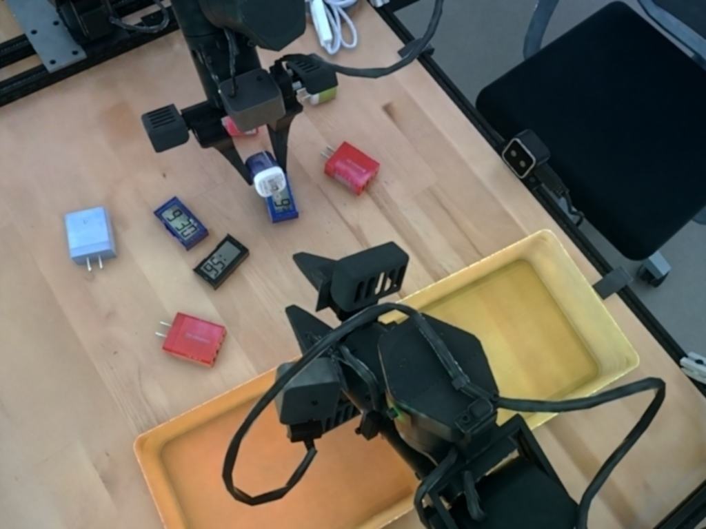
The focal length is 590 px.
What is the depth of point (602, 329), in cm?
66.7
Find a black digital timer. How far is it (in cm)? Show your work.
Location: (221, 263)
Opposite edges: (202, 281), (239, 242)
Size in pixels = sqrt((239 - 202)**2 + (281 - 242)**2) = 54 px
Actual size ~ 6.2 cm
Depth = focal length * actual size / size in pixels = 590 * 6.2 / 54 = 67.7 cm
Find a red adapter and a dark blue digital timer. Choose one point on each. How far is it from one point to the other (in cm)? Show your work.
Red adapter: pixel (201, 340), depth ~ 63.8 cm
Dark blue digital timer: pixel (190, 225), depth ~ 70.0 cm
Offset across the image ~ 13.1 cm
Depth offset = 70.0 - 63.8 = 6.2 cm
Straight-line distance = sqrt(offset across the image**2 + depth offset**2) = sqrt(13.1**2 + 6.2**2) = 14.5 cm
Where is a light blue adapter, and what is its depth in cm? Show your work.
Location: (93, 242)
Opposite edges: (85, 210), (94, 262)
Size in pixels = sqrt((94 - 85)**2 + (262 - 210)**2) = 53 px
Actual size ~ 6.0 cm
Depth = focal length * actual size / size in pixels = 590 * 6.0 / 53 = 66.8 cm
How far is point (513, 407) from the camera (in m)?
0.305
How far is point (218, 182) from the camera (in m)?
0.739
